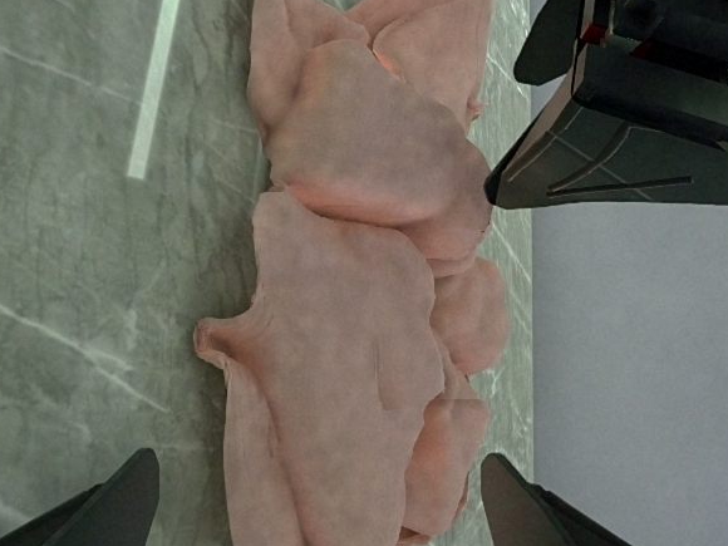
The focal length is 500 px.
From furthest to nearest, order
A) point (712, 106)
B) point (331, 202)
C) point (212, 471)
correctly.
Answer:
point (331, 202)
point (212, 471)
point (712, 106)

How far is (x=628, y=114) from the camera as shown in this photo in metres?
0.15

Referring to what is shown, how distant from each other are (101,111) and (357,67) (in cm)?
10.3

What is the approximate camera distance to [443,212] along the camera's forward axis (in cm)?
24.8

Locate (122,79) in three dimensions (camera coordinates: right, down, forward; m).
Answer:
(-0.083, -0.067, 0.164)

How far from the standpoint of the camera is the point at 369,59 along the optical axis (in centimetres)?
21.1

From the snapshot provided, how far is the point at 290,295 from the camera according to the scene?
0.599 feet

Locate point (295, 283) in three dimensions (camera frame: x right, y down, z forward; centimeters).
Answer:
(-2.6, 0.4, 18.4)

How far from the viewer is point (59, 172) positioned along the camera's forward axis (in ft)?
0.48

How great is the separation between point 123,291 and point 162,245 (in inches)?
0.88

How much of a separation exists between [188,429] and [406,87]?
18.0cm

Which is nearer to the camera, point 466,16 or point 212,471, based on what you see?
point 212,471

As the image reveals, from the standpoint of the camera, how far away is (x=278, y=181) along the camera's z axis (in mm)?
209

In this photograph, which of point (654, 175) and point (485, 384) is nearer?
point (654, 175)

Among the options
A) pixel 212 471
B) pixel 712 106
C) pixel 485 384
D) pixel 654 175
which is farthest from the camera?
pixel 485 384

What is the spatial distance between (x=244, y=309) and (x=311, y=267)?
0.136 ft

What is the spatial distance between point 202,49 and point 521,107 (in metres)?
0.51

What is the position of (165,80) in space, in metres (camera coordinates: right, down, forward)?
(-0.075, -0.072, 0.179)

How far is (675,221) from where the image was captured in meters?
0.55

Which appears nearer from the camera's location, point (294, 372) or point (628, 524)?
point (294, 372)

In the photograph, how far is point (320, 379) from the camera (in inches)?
7.29

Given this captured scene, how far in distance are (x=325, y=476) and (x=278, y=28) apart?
177 millimetres

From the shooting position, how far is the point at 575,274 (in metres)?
0.60
